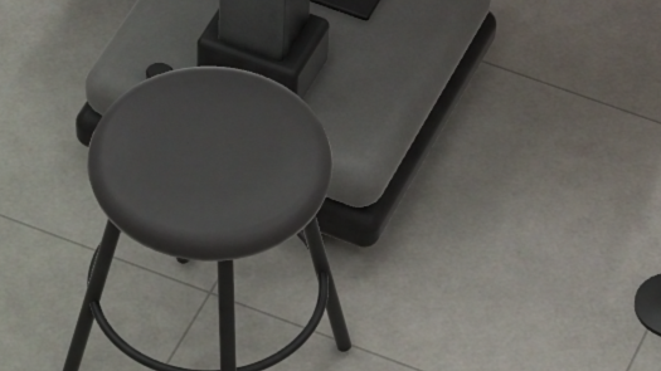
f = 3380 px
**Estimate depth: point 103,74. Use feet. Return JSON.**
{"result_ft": 16.2}

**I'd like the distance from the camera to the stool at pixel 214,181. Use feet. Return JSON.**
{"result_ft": 14.5}

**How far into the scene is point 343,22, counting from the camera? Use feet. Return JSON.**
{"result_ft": 16.4}

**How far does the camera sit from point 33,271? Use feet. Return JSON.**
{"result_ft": 16.1}

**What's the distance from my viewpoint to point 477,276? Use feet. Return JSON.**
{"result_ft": 16.2}

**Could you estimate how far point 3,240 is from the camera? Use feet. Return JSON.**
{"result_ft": 16.3}

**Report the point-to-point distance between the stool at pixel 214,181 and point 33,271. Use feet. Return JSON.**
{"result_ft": 1.9}

